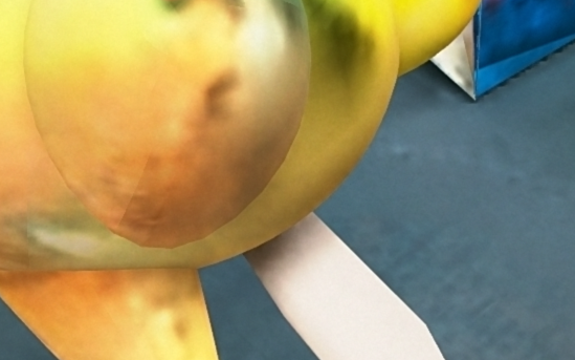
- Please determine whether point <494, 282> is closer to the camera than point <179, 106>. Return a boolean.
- false
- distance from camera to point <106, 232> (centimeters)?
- 37 centimetres
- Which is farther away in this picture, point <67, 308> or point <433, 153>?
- point <433, 153>
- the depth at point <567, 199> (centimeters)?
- 55 centimetres
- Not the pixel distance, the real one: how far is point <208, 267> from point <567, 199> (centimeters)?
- 9 centimetres
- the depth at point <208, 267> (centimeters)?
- 53 centimetres
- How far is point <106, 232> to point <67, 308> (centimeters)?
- 2 centimetres
